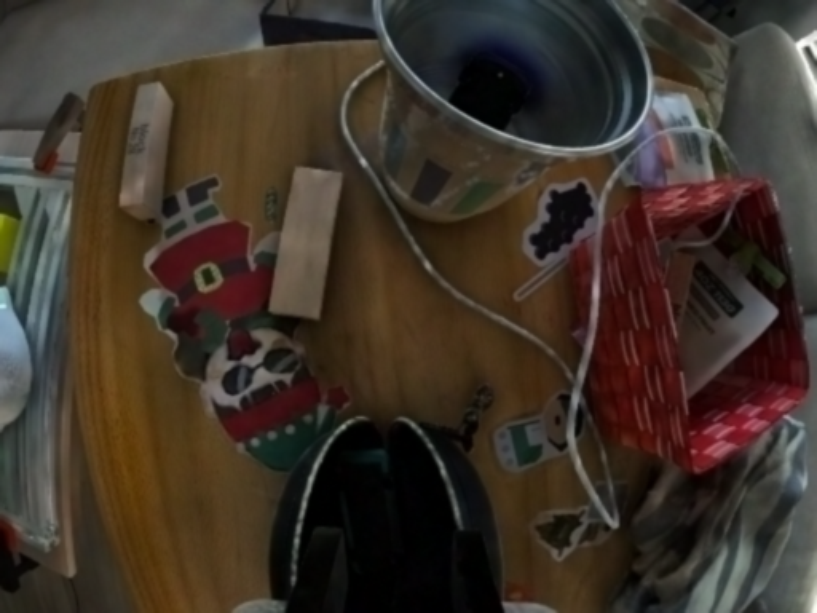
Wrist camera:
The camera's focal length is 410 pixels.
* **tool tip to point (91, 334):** 202 mm
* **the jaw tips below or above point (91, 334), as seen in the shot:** Below
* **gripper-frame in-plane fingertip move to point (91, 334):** Left by 175 mm / up by 42 mm
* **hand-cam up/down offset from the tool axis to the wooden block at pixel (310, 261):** Up by 78 mm
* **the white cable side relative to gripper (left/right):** Right
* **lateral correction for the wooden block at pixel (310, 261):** Left
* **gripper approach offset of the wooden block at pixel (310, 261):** 106 mm
